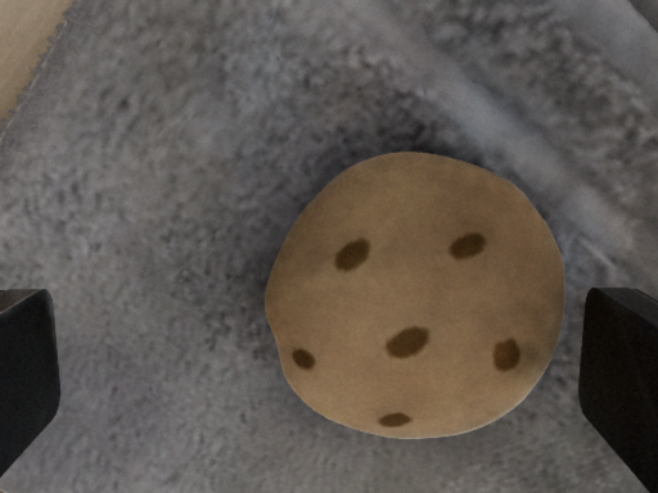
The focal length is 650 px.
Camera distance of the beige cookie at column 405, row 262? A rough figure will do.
10 cm
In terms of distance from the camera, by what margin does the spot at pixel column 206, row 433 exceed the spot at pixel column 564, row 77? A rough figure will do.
2 cm
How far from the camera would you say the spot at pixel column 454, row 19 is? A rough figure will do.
12 cm
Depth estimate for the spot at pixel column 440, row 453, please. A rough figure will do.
15 cm
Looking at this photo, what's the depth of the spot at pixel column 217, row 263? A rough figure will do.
14 cm
